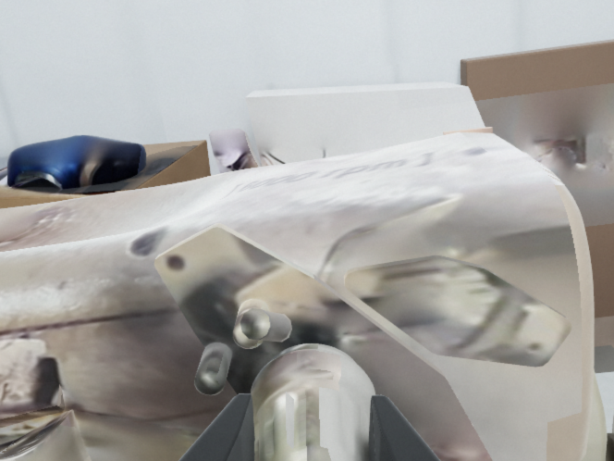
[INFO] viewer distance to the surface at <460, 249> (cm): 16.3
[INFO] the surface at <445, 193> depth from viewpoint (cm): 17.4
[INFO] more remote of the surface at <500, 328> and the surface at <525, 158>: surface at <525, 158>
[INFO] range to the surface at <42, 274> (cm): 17.2
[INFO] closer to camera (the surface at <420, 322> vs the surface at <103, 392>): surface at <420, 322>
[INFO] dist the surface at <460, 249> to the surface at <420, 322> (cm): 3.0
